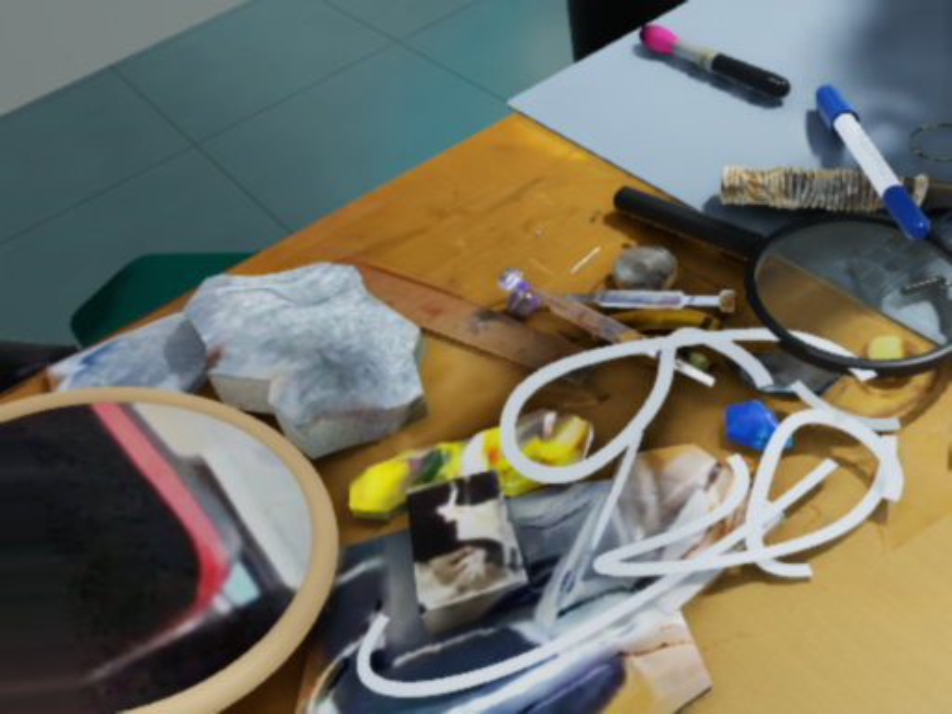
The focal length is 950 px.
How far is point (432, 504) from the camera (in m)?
0.330
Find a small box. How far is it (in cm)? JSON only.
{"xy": [462, 545], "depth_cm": 31.6}
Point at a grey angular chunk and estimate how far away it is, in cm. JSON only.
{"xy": [283, 322], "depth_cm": 40.5}
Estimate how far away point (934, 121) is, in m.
0.454
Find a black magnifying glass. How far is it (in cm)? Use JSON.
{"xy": [798, 274], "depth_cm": 37.9}
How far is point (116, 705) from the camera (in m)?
0.275
